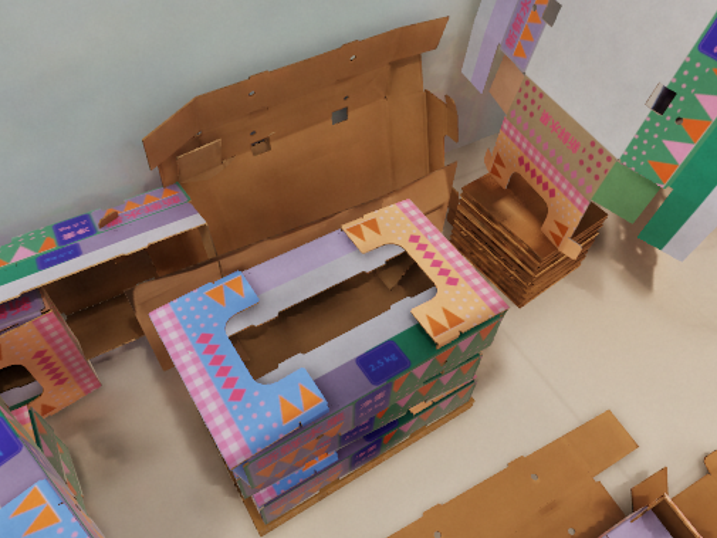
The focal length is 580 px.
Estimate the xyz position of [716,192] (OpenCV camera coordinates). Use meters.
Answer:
(0.526, -0.112, 0.823)

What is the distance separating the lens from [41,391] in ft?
3.223

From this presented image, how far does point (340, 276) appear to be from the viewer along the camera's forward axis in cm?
82.1

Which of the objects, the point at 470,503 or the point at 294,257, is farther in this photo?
the point at 470,503

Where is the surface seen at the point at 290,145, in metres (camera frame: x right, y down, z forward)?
(-0.127, -0.234, 1.127)

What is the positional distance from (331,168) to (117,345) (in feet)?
1.730

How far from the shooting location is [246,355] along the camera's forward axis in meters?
0.828

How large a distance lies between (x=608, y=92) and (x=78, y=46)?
777mm

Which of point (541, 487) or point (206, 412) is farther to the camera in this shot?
point (541, 487)

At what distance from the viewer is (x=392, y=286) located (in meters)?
0.904

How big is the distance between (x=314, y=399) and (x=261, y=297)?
175mm

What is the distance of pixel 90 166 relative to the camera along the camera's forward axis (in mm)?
989

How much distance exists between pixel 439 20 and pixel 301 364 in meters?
0.697

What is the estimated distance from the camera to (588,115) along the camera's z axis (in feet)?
3.025

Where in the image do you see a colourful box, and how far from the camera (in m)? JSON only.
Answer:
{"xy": [324, 303], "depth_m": 0.901}

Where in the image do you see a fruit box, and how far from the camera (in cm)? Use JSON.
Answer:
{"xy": [413, 419], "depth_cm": 90.7}

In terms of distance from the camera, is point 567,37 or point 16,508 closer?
point 16,508

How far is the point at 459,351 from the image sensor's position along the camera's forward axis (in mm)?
797

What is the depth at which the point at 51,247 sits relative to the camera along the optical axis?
0.900 m
